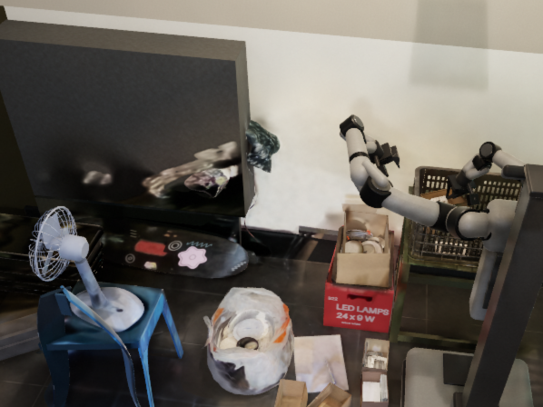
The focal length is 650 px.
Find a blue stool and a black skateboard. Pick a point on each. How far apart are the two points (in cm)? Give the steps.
Blue stool: at (55, 326), depth ≈ 221.6 cm
Black skateboard: at (232, 258), depth ≈ 307.7 cm
Offset across the image ≈ 53.8 cm
Depth offset = 307.7 - 221.6 = 86.1 cm
Distance = sqrt(offset across the image^2 + depth offset^2) = sqrt(53.8^2 + 86.1^2) = 101.5 cm
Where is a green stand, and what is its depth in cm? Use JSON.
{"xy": [402, 276], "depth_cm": 255.9}
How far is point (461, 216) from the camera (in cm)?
186.5
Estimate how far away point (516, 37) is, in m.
2.367
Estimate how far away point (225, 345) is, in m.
2.701
